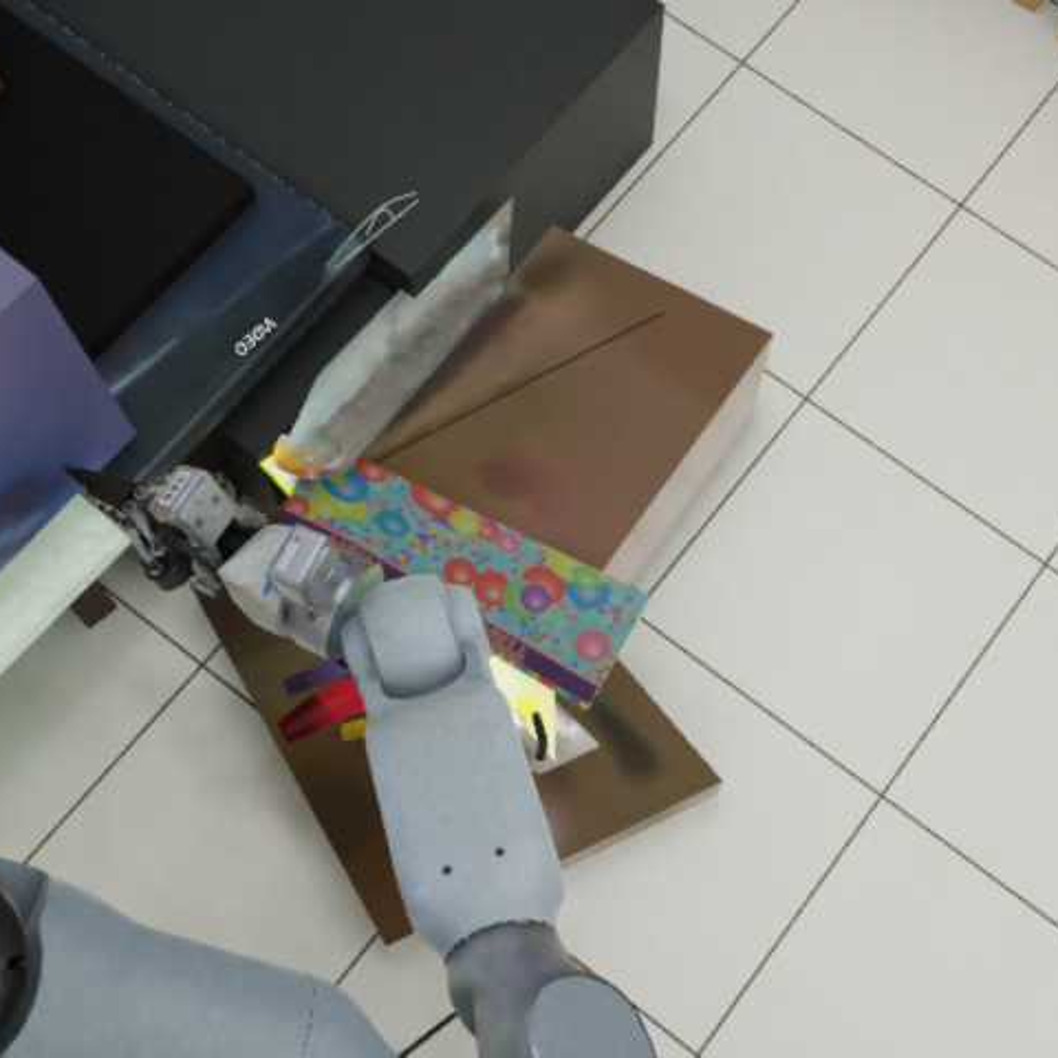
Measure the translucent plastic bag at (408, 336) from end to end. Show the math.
Actual size ≈ 32.6 cm
Endpoints: (289, 473), (511, 219)
Apparent size = sqrt((511 - 289)^2 + (473 - 219)^2) = 337 px
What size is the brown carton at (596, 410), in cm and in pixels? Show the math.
Actual size ≈ 29.2 cm
Endpoints: (458, 341), (714, 469)
Apparent size = sqrt((714 - 458)^2 + (469 - 341)^2) = 286 px
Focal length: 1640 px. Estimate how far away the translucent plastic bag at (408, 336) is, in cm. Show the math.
Depth = focal length * actual size / apparent size = 1640 * 32.6 / 337 = 158.6 cm
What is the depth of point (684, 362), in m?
1.53
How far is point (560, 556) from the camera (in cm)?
144.7
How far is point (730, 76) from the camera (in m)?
1.86
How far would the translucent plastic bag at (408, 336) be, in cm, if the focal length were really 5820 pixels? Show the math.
Depth = focal length * actual size / apparent size = 5820 * 32.6 / 337 = 563.0 cm
